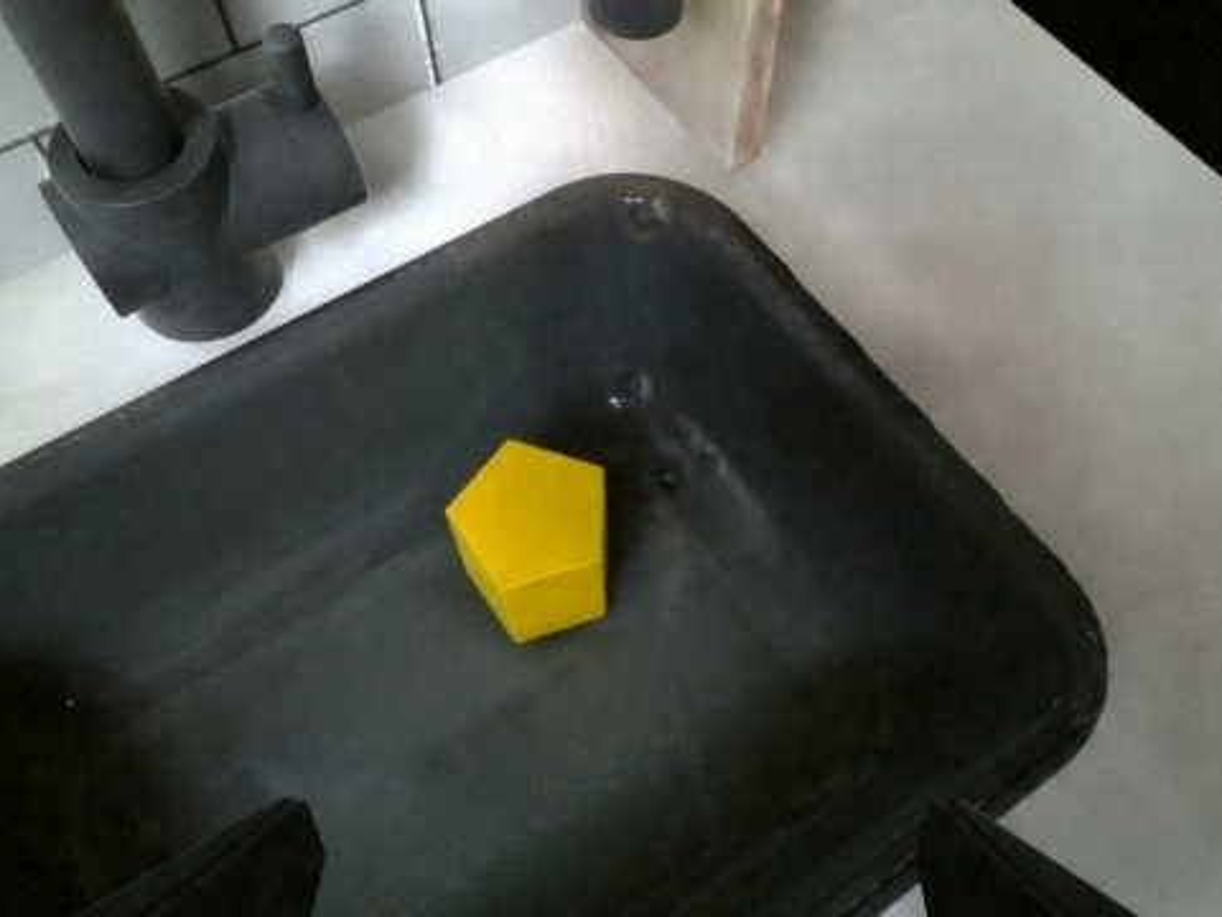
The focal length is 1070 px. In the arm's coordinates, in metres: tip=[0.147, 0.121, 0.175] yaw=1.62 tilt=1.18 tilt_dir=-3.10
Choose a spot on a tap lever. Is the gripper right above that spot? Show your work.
Tap lever: pixel (294, 110)
Going straight down, the gripper lands: below the picture
Gap right in the picture ~ -0.073 m
Gap up in the picture ~ 0.158 m
Picture right, in the arm's axes = (cos(yaw), sin(yaw)) = (cos(1.62), sin(1.62)) = (-0.049, 0.999)
Picture up, in the arm's axes = (-sin(yaw), cos(yaw)) = (-0.999, -0.049)
Move = gap right * picture right + gap up * picture up = -0.073 * (-0.049, 0.999) + 0.158 * (-0.999, -0.049) = (-0.154, -0.081) m
New position = tip + move = (0.147, 0.121) + (-0.154, -0.081) = (-0.007, 0.040) m
Distance to move = sqrt((-0.154)**2 + (-0.081)**2) = 0.174 m
Lined up (within 0.02 m)? 0.174 >= 0.02, so no
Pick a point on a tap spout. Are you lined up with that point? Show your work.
Tap spout: pixel (82, 72)
Going straight down, the gripper lands: below the picture
Gap right in the picture ~ -0.098 m
Gap up in the picture ~ 0.132 m
Picture right, in the arm's axes = (cos(yaw), sin(yaw)) = (cos(1.62), sin(1.62)) = (-0.049, 0.999)
Picture up, in the arm's axes = (-sin(yaw), cos(yaw)) = (-0.999, -0.049)
Move = gap right * picture right + gap up * picture up = -0.098 * (-0.049, 0.999) + 0.132 * (-0.999, -0.049) = (-0.127, -0.104) m
New position = tip + move = (0.147, 0.121) + (-0.127, -0.104) = (0.020, 0.017) m
Distance to move = sqrt((-0.127)**2 + (-0.104)**2) = 0.164 m
Lined up (within 0.02 m)? 0.164 >= 0.02, so no
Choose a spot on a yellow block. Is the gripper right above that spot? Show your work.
Yellow block: pixel (510, 531)
Going straight down, the gripper lands: below the picture
Gap right in the picture ~ -0.028 m
Gap up in the picture ~ 0.084 m
Picture right, in the arm's axes = (cos(yaw), sin(yaw)) = (cos(1.62), sin(1.62)) = (-0.049, 0.999)
Picture up, in the arm's axes = (-sin(yaw), cos(yaw)) = (-0.999, -0.049)
Move = gap right * picture right + gap up * picture up = -0.028 * (-0.049, 0.999) + 0.084 * (-0.999, -0.049) = (-0.083, -0.032) m
New position = tip + move = (0.147, 0.121) + (-0.083, -0.032) = (0.064, 0.089) m
Distance to move = sqrt((-0.083)**2 + (-0.032)**2) = 0.089 m
Lined up (within 0.02 m)? 0.089 >= 0.02, so no
